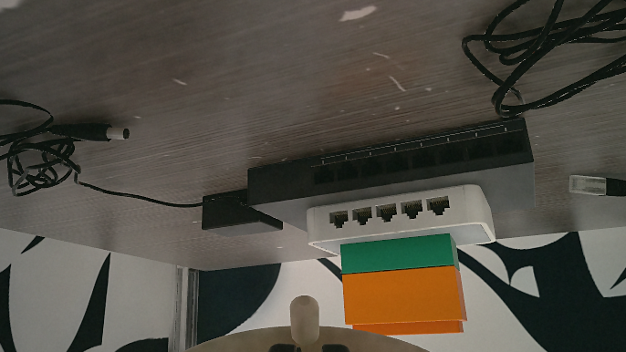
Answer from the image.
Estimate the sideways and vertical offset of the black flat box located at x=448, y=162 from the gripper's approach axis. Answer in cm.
Right by 7.7 cm, down by 5.5 cm.
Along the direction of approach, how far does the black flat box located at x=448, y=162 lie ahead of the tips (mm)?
169 mm.
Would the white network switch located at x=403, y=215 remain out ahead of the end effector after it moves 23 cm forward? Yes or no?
No.
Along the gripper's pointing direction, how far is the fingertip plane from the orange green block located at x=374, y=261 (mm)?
160 mm.
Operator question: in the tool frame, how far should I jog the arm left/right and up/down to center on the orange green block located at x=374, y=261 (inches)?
Right by 1.6 in, down by 4.6 in.
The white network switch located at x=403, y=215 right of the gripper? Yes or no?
Yes.
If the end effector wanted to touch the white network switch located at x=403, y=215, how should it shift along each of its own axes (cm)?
Right by 5.5 cm, down by 8.5 cm, forward by 16.0 cm.
